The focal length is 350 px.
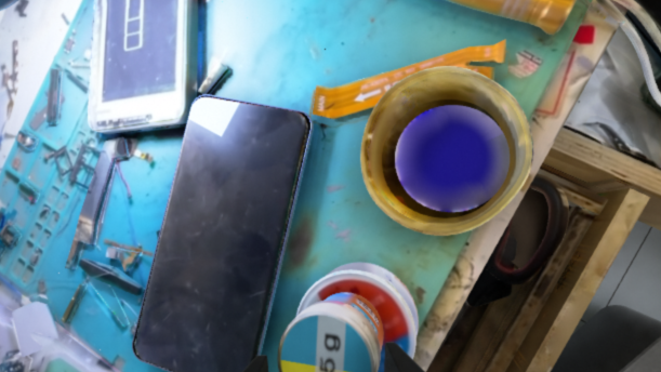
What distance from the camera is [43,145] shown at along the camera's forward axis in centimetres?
25.5

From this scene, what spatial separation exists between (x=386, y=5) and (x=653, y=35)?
131 millimetres

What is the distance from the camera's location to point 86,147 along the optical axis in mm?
245

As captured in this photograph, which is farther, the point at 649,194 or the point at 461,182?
the point at 649,194

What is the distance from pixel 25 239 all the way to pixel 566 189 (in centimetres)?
36.9

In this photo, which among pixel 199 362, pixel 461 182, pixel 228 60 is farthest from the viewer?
pixel 228 60

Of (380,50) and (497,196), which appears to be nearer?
(497,196)

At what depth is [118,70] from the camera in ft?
0.745

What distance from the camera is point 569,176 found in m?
0.268

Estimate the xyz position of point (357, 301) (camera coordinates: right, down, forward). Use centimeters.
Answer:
(1.2, 5.0, 15.2)

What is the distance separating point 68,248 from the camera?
9.50 inches

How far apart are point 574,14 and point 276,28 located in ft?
0.528

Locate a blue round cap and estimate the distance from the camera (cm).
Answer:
(472, 161), 15.6 cm

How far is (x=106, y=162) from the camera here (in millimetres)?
234

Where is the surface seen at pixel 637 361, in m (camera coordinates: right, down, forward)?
(0.492, 0.281, 0.561)

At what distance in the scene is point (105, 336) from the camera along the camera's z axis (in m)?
0.228

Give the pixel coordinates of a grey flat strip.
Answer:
(88, 208)

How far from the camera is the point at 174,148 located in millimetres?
227

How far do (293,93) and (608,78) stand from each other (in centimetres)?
25.0
